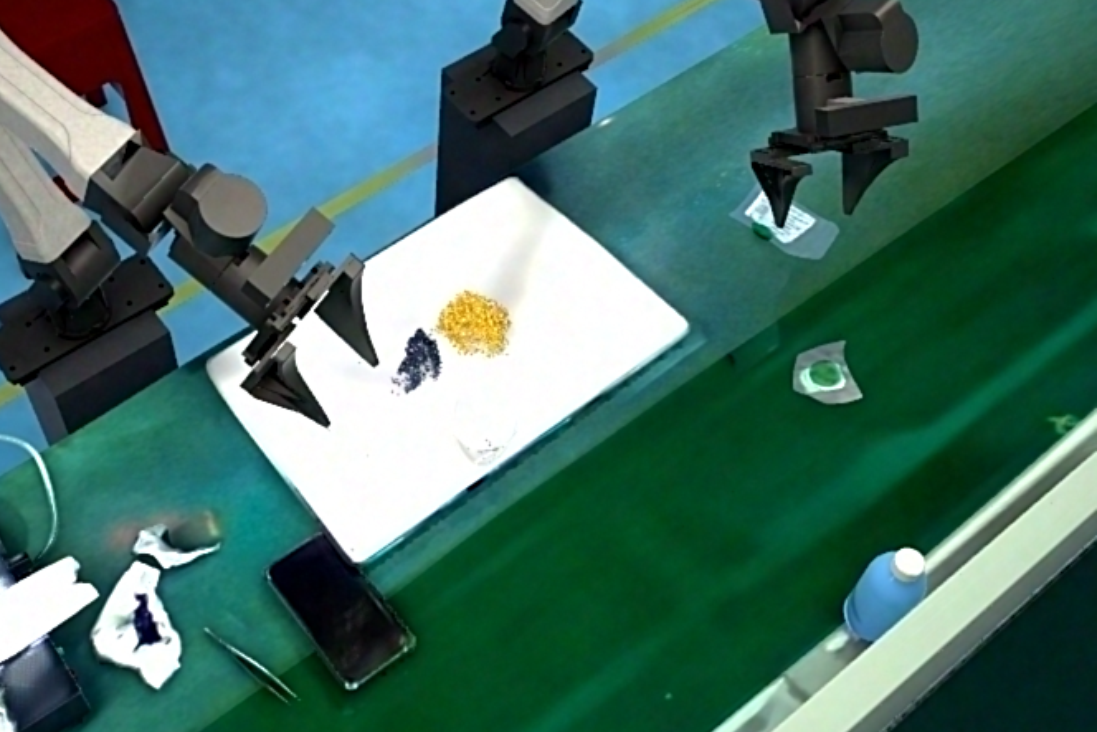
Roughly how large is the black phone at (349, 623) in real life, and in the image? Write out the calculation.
Physical size ≈ 15.1 cm
Edges: (293, 548), (384, 670)
Size in pixels = sqrt((384 - 293)^2 + (670 - 548)^2) = 152 px
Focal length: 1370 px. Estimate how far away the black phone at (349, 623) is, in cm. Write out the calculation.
Distance from the camera = focal length * physical size / size in pixels = 1370 * 15.1 / 152 = 136.1 cm
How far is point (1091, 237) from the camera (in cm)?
161.8
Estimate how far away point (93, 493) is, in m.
1.370
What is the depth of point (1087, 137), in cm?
170.8
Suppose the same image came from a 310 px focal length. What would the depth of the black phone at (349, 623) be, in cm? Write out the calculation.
Distance from the camera = focal length * physical size / size in pixels = 310 * 15.1 / 152 = 30.8 cm
